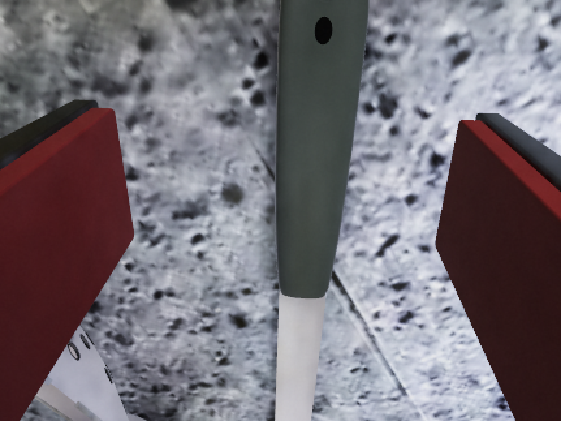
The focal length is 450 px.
**Question:** How far is the spot at [223, 407] away from the dark handled steel ladle seen at [302, 253] (inches)?
**Answer:** About 4.1 inches

**Question:** Quick check: how far is the spot at [39, 205] from the spot at [355, 174] (inches)?
**Answer:** About 4.8 inches

**Question:** Farther one, the spot at [483, 383] or the spot at [486, 71]?
**Answer:** The spot at [483, 383]

**Question:** Tell me which of the spot at [355, 174] and the spot at [354, 34] is more distant from the lens.
**Answer:** The spot at [355, 174]

